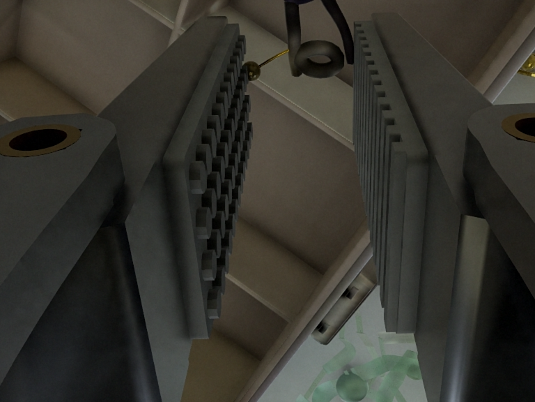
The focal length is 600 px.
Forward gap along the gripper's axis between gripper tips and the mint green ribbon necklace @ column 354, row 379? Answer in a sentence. Along the tool axis, the mint green ribbon necklace @ column 354, row 379 sits beyond the tool tip by 9.2cm.
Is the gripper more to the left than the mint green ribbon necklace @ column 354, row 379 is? yes
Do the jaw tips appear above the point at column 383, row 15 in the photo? No.
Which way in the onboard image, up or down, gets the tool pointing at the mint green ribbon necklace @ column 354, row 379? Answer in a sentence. In image space, the end effector points at the mint green ribbon necklace @ column 354, row 379 after moving down.
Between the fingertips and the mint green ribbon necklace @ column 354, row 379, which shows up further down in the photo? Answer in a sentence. In the photo, the mint green ribbon necklace @ column 354, row 379 appears further down.
